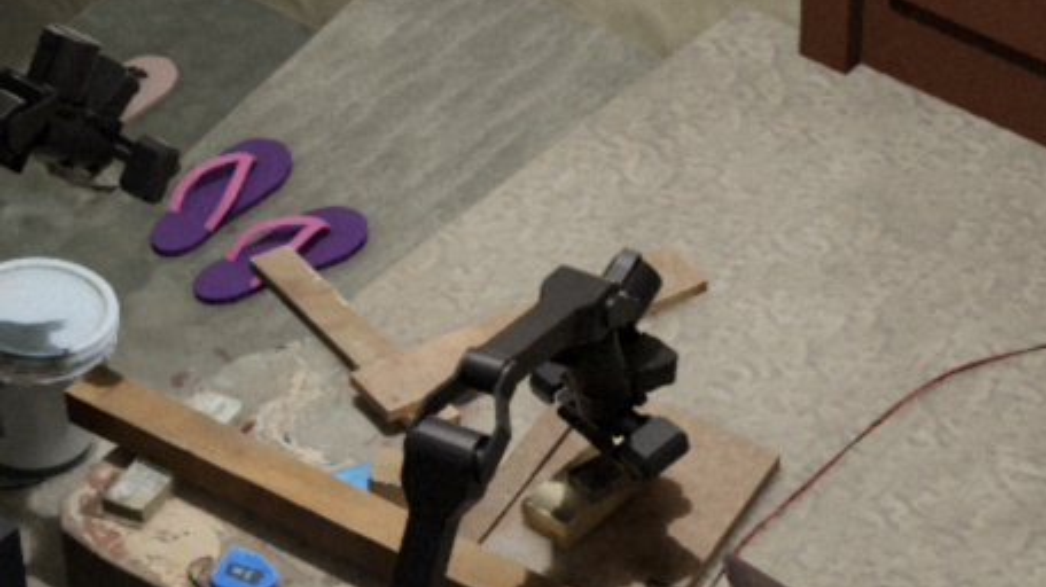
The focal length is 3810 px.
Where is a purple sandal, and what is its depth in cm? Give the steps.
Location: (182, 223)
Endpoints: (197, 167), (233, 218)
Apparent size = sqrt((233 - 197)**2 + (218 - 167)**2) = 62 px
Actual size ~ 7.7 cm
Distance = focal length * actual size / apparent size = 3810 * 7.7 / 62 = 473.2 cm
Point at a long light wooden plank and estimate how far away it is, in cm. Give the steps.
Location: (363, 537)
Endpoints: (222, 495), (251, 436)
Apparent size = sqrt((251 - 222)**2 + (495 - 436)**2) = 66 px
Actual size ~ 6.8 cm
Distance = focal length * actual size / apparent size = 3810 * 6.8 / 66 = 392.5 cm
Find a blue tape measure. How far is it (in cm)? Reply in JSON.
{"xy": [230, 581], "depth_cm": 381.1}
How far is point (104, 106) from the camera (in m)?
3.826
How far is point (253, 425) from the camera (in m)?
4.040
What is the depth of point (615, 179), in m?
4.361
